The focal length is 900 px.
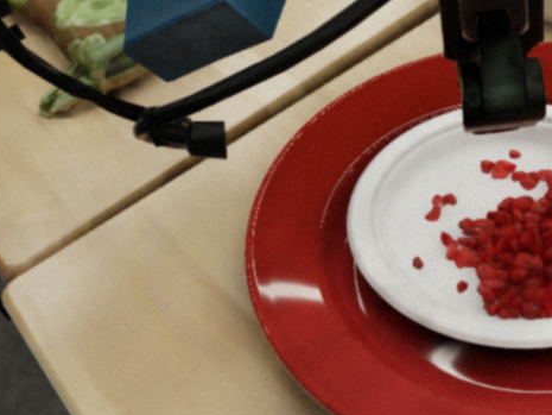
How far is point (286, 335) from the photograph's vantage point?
39.5 centimetres

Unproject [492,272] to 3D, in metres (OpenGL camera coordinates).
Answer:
(0.098, -0.030, -0.413)

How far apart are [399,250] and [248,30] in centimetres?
22.1

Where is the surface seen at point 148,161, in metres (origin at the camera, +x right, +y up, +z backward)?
(-0.074, 0.027, -0.525)

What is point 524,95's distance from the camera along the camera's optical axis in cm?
29.7

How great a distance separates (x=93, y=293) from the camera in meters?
0.46

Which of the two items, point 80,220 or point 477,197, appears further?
point 80,220

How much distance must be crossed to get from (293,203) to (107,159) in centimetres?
13.6

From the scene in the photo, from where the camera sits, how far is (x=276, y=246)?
43.5cm

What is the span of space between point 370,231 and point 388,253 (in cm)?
1.4

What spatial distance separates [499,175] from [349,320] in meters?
0.12

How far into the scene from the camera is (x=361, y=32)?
573 millimetres

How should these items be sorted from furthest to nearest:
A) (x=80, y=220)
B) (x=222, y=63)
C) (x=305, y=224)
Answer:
1. (x=222, y=63)
2. (x=80, y=220)
3. (x=305, y=224)

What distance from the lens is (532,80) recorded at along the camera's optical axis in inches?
11.74

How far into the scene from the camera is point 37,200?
1.700 ft

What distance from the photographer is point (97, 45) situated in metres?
0.56

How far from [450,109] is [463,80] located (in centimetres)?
18.7

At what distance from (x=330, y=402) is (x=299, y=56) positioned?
18.5cm

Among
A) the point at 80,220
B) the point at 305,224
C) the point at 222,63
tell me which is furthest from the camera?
the point at 222,63

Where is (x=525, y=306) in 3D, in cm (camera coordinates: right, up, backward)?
(11.0, -4.4, -40.1)

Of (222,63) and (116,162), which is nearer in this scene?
(116,162)

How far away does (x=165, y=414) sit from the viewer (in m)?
0.41
